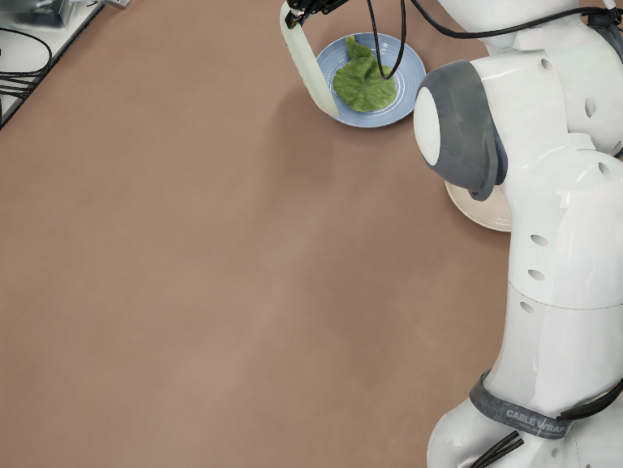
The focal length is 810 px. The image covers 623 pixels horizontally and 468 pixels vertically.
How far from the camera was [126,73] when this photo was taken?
1441 mm

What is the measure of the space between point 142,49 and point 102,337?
54.6 cm

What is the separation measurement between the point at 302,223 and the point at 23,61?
0.623 metres

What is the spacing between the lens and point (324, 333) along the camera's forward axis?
47.62 inches

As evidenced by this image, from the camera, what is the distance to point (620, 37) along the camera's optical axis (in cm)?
68.6

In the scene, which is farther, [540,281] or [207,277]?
[207,277]

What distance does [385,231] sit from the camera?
128.0cm

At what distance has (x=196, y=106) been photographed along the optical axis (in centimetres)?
140.3

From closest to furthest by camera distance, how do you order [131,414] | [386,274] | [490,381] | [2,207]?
[490,381], [131,414], [386,274], [2,207]

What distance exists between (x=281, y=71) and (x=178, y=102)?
7.47 inches

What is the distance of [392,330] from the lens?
47.53 inches

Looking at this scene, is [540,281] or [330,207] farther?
[330,207]

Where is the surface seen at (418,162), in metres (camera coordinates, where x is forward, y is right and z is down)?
(1.334, 0.178, -0.119)

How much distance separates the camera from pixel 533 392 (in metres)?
0.690

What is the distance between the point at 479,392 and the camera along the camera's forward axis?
2.423 feet

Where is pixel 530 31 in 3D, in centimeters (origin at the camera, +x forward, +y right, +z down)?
(67.7, 18.4, -17.0)

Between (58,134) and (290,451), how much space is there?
0.675 m
